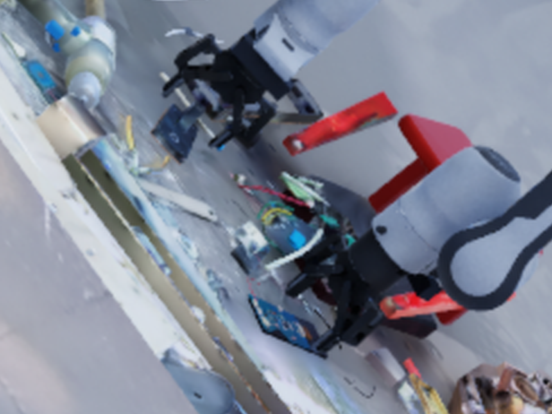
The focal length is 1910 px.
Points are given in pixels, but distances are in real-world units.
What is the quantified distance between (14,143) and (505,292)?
1.949 feet

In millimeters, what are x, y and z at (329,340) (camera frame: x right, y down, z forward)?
(67, 168, 2399)

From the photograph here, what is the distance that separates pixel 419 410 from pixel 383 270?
333 mm

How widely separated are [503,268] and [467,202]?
4.76 inches

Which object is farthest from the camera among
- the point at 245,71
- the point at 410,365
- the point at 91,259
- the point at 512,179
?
the point at 410,365

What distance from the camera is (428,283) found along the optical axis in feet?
7.892

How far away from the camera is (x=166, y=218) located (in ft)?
7.777

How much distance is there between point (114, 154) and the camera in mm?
2339

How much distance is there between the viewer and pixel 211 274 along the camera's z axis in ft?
7.717

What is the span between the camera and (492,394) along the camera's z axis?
269.2 cm

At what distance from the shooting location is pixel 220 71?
99.12 inches

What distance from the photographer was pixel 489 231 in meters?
2.228

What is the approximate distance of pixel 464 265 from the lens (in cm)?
222.8

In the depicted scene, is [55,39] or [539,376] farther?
[539,376]

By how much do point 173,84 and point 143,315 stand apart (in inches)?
19.80

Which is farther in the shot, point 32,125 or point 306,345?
point 306,345

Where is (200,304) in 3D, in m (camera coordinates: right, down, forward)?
(-0.090, 0.115, 2.259)

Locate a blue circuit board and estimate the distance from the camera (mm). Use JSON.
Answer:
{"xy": [302, 331], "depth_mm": 2463}
